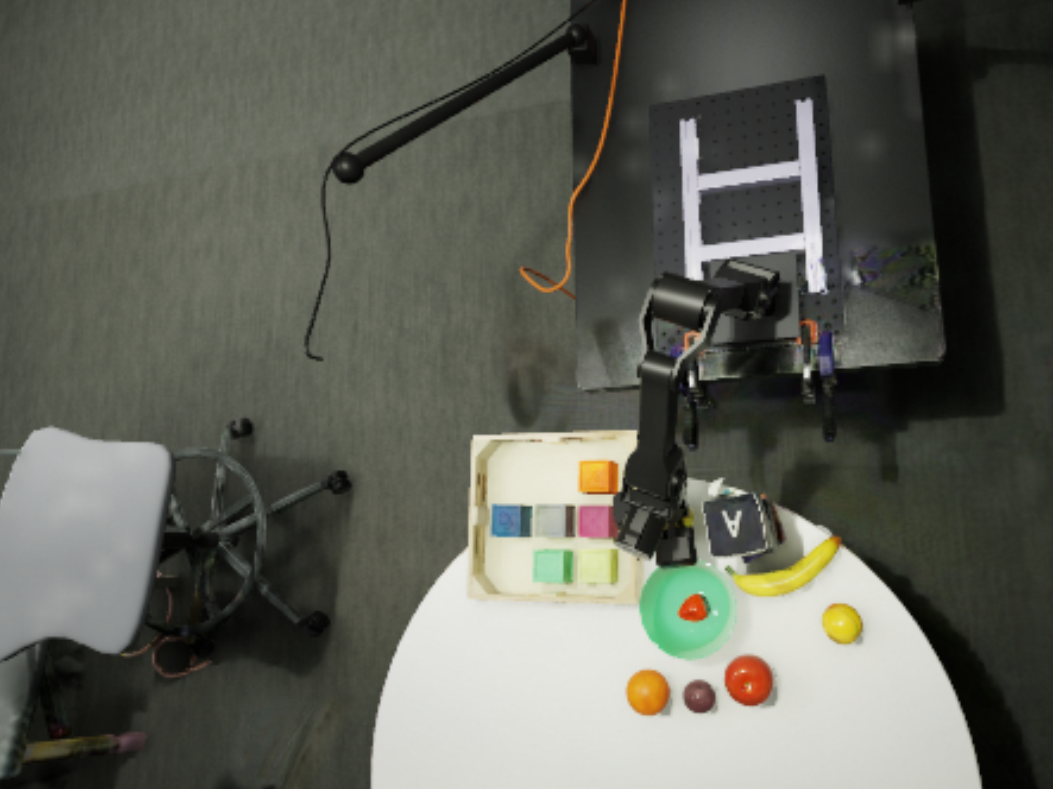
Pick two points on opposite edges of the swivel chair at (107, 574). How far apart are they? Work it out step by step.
Real span: about 48.7 cm
Edge pixels: (103, 442), (110, 653)
Apparent span = sqrt((110 - 103)^2 + (653 - 442)^2) = 211 px
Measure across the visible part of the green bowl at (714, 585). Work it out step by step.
Real span: about 15.3 cm
Edge pixels: (641, 620), (736, 603)
Apparent span = sqrt((736 - 641)^2 + (620 - 603)^2) = 97 px
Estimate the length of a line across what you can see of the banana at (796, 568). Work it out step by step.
Real span: about 15.7 cm
Edge pixels: (737, 585), (834, 558)
Apparent span = sqrt((834 - 737)^2 + (585 - 558)^2) = 101 px
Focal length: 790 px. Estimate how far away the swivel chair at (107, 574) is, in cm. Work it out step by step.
Distance from the camera = focal length * real span / apparent span = 790 * 48.7 / 211 = 182.3 cm
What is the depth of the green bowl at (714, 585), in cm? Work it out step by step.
Distance from the camera = focal length * real span / apparent span = 790 * 15.3 / 97 = 124.6 cm
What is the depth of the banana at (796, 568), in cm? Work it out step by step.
Distance from the camera = focal length * real span / apparent span = 790 * 15.7 / 101 = 122.8 cm
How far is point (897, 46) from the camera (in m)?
1.315
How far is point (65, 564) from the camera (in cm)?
184.5
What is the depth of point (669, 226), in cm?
136.2
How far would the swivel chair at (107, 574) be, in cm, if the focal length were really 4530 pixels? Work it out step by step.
Distance from the camera = focal length * real span / apparent span = 4530 * 48.7 / 211 = 1045.5 cm
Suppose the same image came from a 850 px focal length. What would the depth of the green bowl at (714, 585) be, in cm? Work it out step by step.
Distance from the camera = focal length * real span / apparent span = 850 * 15.3 / 97 = 134.1 cm
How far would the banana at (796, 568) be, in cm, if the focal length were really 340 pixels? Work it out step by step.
Distance from the camera = focal length * real span / apparent span = 340 * 15.7 / 101 = 52.9 cm
